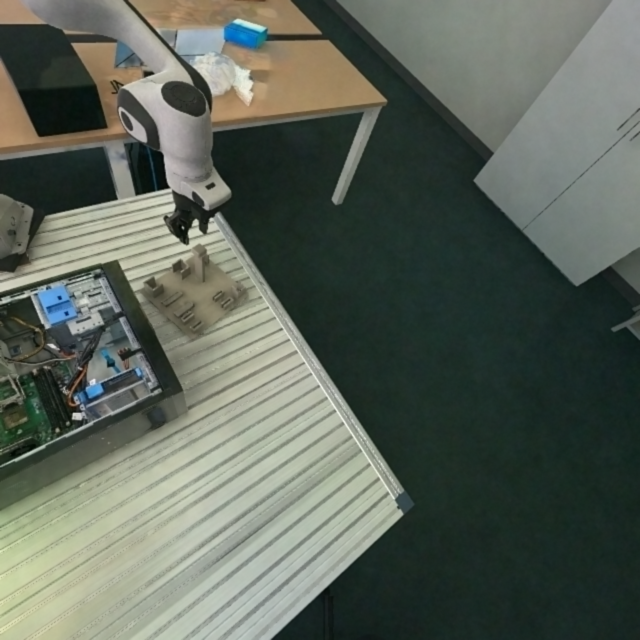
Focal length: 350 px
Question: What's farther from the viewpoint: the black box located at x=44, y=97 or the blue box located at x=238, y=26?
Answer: blue box

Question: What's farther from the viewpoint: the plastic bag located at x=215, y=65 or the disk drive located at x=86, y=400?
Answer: plastic bag

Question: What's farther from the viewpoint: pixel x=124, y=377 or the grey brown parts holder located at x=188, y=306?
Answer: grey brown parts holder located at x=188, y=306

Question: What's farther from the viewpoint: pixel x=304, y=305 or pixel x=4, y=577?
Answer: pixel x=304, y=305

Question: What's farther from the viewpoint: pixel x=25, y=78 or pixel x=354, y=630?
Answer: pixel x=354, y=630

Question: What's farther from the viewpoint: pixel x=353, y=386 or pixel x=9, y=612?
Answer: pixel x=353, y=386

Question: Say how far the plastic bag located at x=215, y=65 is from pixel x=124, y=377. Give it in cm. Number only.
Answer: 146.2

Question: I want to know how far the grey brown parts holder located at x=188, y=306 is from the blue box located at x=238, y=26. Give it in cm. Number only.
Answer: 164.2

